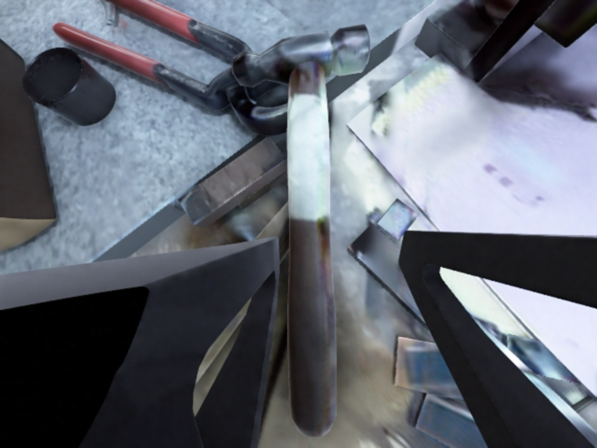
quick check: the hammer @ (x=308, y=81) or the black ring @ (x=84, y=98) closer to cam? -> hammer
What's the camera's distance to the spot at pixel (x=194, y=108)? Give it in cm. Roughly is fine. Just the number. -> 15
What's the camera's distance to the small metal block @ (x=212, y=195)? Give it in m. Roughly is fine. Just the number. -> 0.13
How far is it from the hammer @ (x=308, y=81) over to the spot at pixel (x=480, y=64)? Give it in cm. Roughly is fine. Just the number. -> 14
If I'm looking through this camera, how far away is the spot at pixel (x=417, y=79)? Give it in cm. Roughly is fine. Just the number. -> 16
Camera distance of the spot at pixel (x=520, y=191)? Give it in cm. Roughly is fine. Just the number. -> 15
